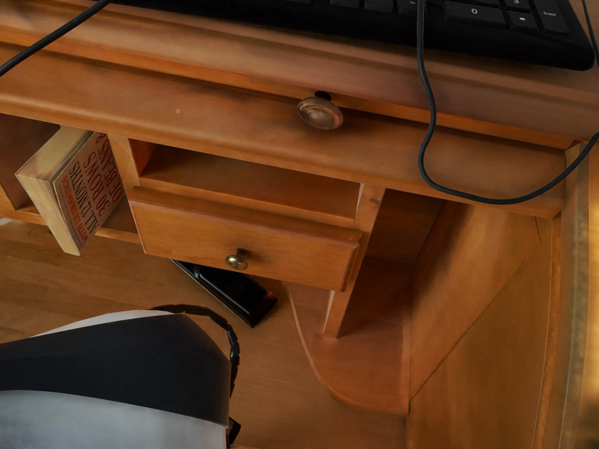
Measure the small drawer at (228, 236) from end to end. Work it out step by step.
True size ≈ 20.5 cm
Opposite edges: (133, 218), (354, 262)
Size in the image = √((354 - 133)² + (262 - 218)²) = 225 px
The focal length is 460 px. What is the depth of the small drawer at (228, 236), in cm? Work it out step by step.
Distance from the camera = focal length · true size / size in the image = 460 · 20.5 / 225 = 41.9 cm
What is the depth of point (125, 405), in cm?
18.5
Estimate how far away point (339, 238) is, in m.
0.408
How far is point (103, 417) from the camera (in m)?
0.181
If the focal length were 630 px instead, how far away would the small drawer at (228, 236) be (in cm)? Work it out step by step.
Distance from the camera = focal length · true size / size in the image = 630 · 20.5 / 225 = 57.4 cm
